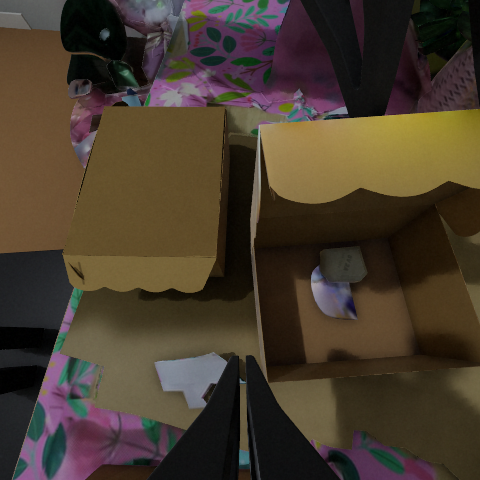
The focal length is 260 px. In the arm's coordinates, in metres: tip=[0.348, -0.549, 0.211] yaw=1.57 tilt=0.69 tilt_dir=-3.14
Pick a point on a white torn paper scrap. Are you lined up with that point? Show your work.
White torn paper scrap: at (179, 375)
Where the gripper would land, going straight down: (243, 349)
Error right in the image ≈ -0.053 m
Error up in the image ≈ -0.018 m
Image right, in the arm's axes = (cos(yaw), sin(yaw)) = (cos(1.57), sin(1.57)) = (0.001, 1.000)
Image up, in the arm's axes = (-sin(yaw), cos(yaw)) = (-1.000, 0.001)
Move = error right × image right + error up × image up = -0.053 × (0.001, 1.000) + (-0.018) × (-1.000, 0.001) = (0.018, -0.053) m
Target = tip + move = (0.348, -0.549) + (0.018, -0.053) = (0.366, -0.602) m
Length of the move = √(0.018² + (-0.053)²) = 0.056 m
Lined up (within 0.02 m)? 0.056 ≥ 0.02, so no
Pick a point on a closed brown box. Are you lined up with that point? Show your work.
Closed brown box: at (148, 214)
Where the gripper would land, going straight down: (243, 349)
Error right in the image ≈ -0.070 m
Error up in the image ≈ 0.100 m
Image right, in the arm's axes = (cos(yaw), sin(yaw)) = (cos(1.57), sin(1.57)) = (0.001, 1.000)
Image up, in the arm's axes = (-sin(yaw), cos(yaw)) = (-1.000, 0.001)
Move = error right × image right + error up × image up = -0.070 × (0.001, 1.000) + 0.100 × (-1.000, 0.001) = (-0.100, -0.070) m
Target = tip + move = (0.348, -0.549) + (-0.100, -0.070) = (0.248, -0.619) m
Length of the move = √((-0.100)² + (-0.070)²) = 0.122 m
Lined up (within 0.02 m)? 0.122 ≥ 0.02, so no
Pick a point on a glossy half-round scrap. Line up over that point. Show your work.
Glossy half-round scrap: at (326, 297)
Where the gripper would land, going straight down: (243, 349)
Error right in the image ≈ 0.076 m
Error up in the image ≈ 0.043 m
Image right, in the arm's axes = (cos(yaw), sin(yaw)) = (cos(1.57), sin(1.57)) = (0.001, 1.000)
Image up, in the arm's axes = (-sin(yaw), cos(yaw)) = (-1.000, 0.001)
Move = error right × image right + error up × image up = 0.076 × (0.001, 1.000) + 0.043 × (-1.000, 0.001) = (-0.043, 0.076) m
Target = tip + move = (0.348, -0.549) + (-0.043, 0.076) = (0.305, -0.473) m
Length of the move = √((-0.043)² + 0.076²) = 0.087 m
Lined up to begin with (within 0.02 m)? 0.087 ≥ 0.02, so no
